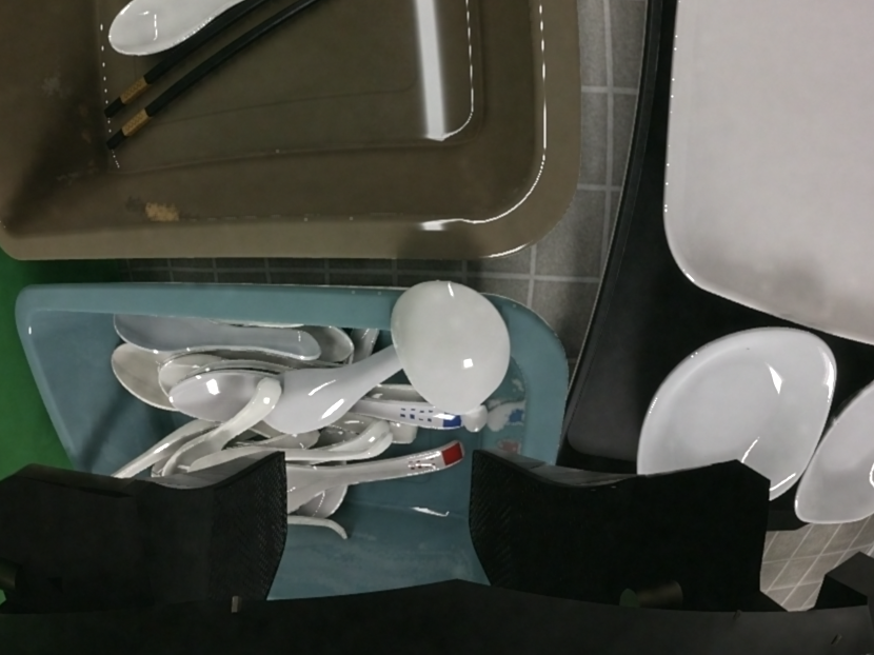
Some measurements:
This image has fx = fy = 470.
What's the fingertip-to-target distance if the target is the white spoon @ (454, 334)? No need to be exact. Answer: 5 cm
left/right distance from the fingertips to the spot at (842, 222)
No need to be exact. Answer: 25 cm to the right
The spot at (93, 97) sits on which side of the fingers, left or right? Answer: left
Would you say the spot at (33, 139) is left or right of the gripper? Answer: left
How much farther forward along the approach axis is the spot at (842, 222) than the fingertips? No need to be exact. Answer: 4 cm
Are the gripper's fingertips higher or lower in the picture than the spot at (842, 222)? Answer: lower
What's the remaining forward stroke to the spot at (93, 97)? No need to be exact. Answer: 14 cm
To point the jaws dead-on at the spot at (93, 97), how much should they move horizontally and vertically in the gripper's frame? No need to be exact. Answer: 18 cm to the left and 18 cm up
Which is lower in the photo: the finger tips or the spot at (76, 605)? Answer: the spot at (76, 605)
